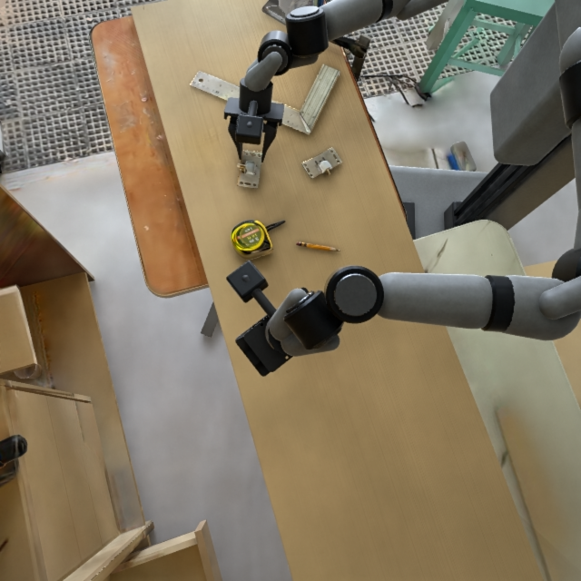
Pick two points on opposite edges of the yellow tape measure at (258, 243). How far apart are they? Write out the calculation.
Physical size ≈ 6.4 cm
Edge pixels: (258, 221), (258, 257)
Size in the image = 257 - 221 = 36 px
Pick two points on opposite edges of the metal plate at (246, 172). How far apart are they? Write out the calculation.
Physical size ≈ 4.1 cm
Edge pixels: (238, 167), (260, 170)
Size in the image = √((260 - 238)² + (170 - 167)²) = 22 px
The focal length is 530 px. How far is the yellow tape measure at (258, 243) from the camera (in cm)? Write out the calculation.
Depth = focal length · physical size / size in the image = 530 · 6.4 / 36 = 94.2 cm
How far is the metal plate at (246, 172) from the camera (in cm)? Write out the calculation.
Depth = focal length · physical size / size in the image = 530 · 4.1 / 22 = 98.8 cm
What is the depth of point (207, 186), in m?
1.001
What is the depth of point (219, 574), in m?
1.393
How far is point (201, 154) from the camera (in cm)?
101.7
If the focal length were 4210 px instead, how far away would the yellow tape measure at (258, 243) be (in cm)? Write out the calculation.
Depth = focal length · physical size / size in the image = 4210 · 6.4 / 36 = 748.4 cm
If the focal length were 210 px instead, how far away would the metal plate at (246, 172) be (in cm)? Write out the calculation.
Depth = focal length · physical size / size in the image = 210 · 4.1 / 22 = 39.1 cm
